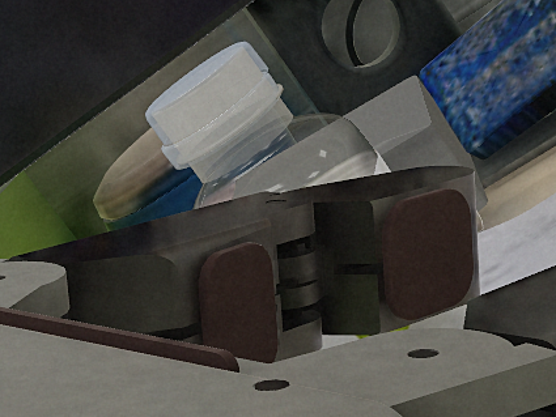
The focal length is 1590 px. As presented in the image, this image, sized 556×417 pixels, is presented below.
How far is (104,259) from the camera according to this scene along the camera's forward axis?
1.077 feet

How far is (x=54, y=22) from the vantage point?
2.793 ft

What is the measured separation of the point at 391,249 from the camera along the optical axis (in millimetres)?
377

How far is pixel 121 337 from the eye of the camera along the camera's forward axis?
257mm

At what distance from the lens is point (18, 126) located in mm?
856

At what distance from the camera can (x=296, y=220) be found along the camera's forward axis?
1.208 feet

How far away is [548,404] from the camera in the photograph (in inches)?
9.45

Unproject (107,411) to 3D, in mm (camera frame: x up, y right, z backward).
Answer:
(-28, -24, -224)

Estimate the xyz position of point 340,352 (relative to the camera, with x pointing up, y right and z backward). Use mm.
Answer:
(-23, 10, -250)

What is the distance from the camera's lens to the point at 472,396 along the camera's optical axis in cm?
23.1

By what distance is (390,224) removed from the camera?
377mm

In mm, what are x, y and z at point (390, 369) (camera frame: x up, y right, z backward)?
(-24, 17, -239)
